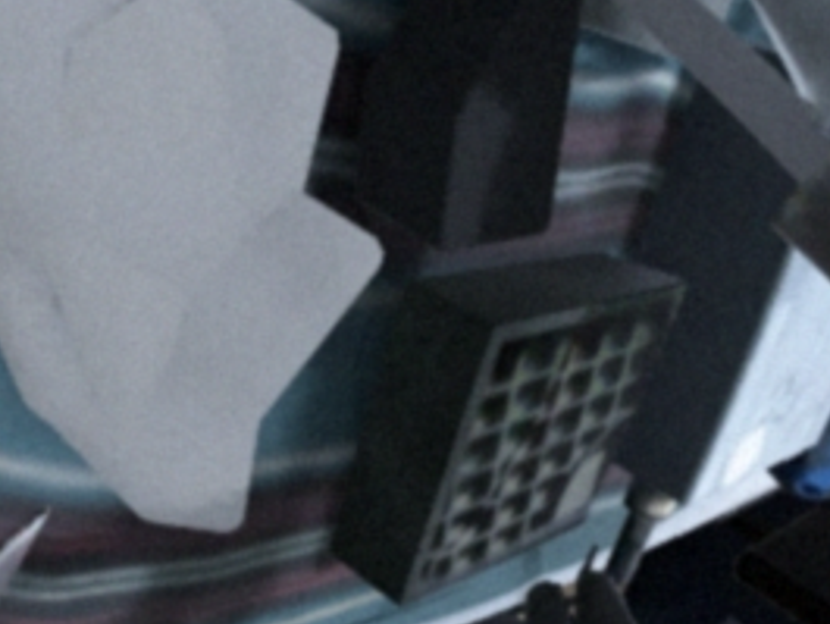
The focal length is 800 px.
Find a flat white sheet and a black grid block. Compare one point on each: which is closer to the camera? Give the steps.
Flat white sheet: pixel (170, 293), depth ≈ 9.4 cm
Black grid block: pixel (487, 478), depth ≈ 13.6 cm
Compare the depths: 9.4 < 13.6
Closer: flat white sheet
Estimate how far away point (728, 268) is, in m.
0.16
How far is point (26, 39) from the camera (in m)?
0.07
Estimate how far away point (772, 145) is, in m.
0.09
